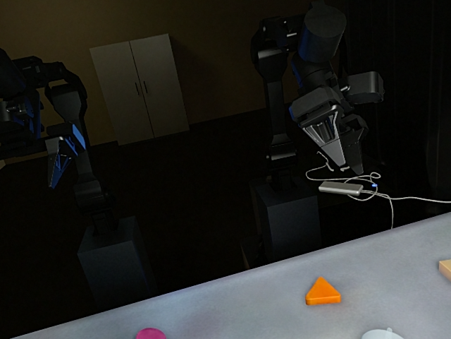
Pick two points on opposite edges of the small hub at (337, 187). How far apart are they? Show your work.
Real span ≈ 12.1 cm
Endpoints: (320, 186), (361, 190)
Span in pixels = √((361 − 320)² + (190 − 186)²) = 41 px
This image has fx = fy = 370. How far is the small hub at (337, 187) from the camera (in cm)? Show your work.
Distance = focal length × real span / span in pixels = 370 × 12.1 / 41 = 109.2 cm
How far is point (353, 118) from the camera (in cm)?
59.9
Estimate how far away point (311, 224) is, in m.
1.02
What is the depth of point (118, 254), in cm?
95.1
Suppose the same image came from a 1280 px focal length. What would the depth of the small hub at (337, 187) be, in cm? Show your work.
Distance = focal length × real span / span in pixels = 1280 × 12.1 / 41 = 377.8 cm
